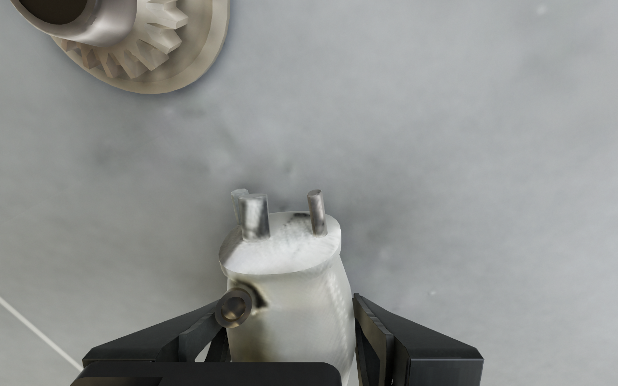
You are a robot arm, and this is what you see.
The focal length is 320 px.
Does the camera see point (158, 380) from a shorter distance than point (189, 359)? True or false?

True

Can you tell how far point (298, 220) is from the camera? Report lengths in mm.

137

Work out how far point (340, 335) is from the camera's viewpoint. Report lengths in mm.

134

